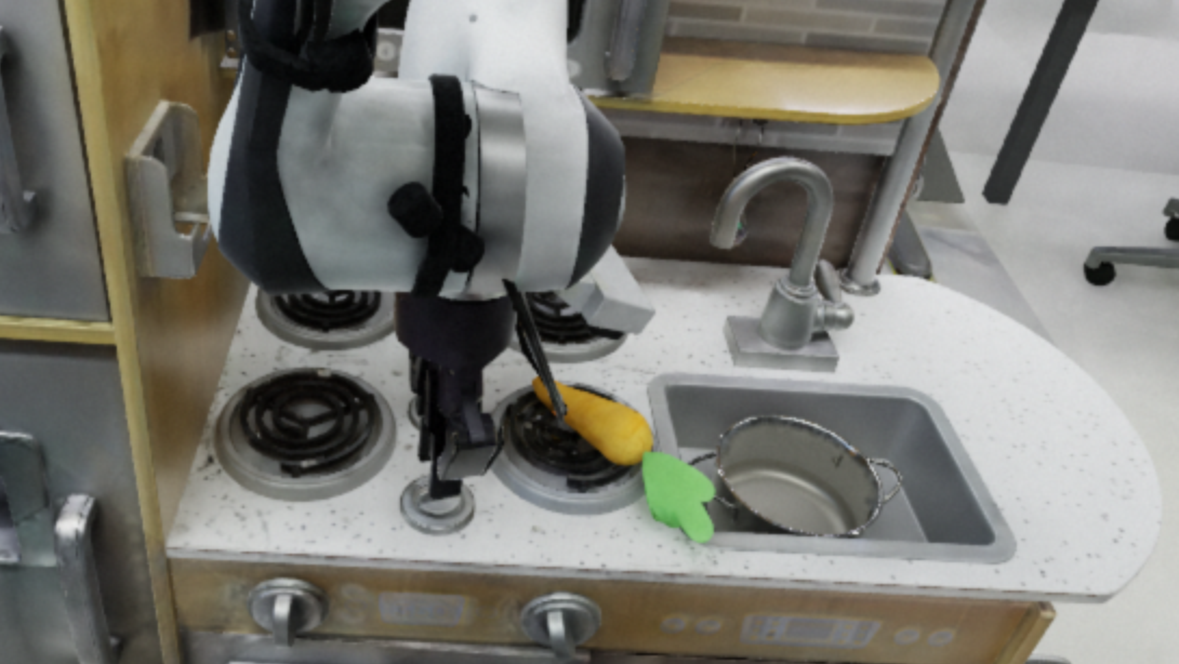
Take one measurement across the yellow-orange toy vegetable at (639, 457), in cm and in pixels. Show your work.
True size ≈ 14.7 cm
Edges: (569, 387), (713, 531)
Size in pixels = √((713 - 569)² + (531 - 387)²) = 204 px
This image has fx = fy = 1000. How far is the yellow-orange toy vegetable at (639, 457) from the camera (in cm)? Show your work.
Depth = focal length × true size / size in pixels = 1000 × 14.7 / 204 = 72.1 cm
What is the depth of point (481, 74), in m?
0.439
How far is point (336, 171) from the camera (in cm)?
39.6
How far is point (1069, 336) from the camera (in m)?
1.941
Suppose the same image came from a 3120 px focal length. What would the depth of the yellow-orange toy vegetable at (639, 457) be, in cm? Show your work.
Depth = focal length × true size / size in pixels = 3120 × 14.7 / 204 = 224.8 cm
